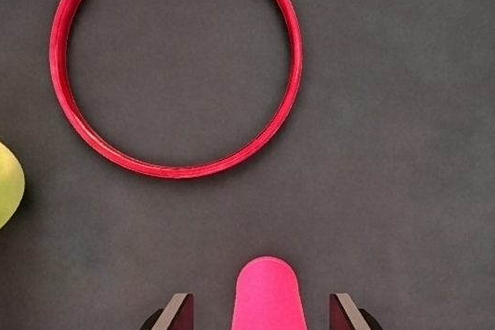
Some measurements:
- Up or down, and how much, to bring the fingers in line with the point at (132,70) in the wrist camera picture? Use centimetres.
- 11.6 centimetres up
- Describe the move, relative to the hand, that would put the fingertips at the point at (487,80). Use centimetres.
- 12.3 centimetres right / 11.1 centimetres up / 2.3 centimetres forward
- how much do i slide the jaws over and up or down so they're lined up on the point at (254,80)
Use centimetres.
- 0.4 centimetres left / 11.0 centimetres up
